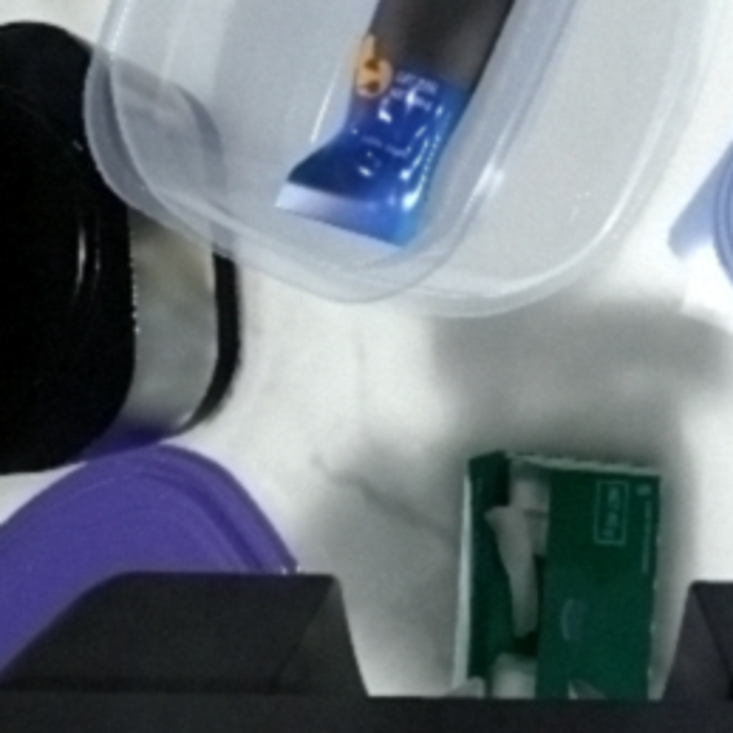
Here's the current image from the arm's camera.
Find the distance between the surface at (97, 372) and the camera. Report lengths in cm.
Around 20.9 cm.

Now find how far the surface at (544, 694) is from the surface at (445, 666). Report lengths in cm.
4.1 cm or so.

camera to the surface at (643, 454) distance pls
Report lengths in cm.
I'd estimate 17.0 cm.

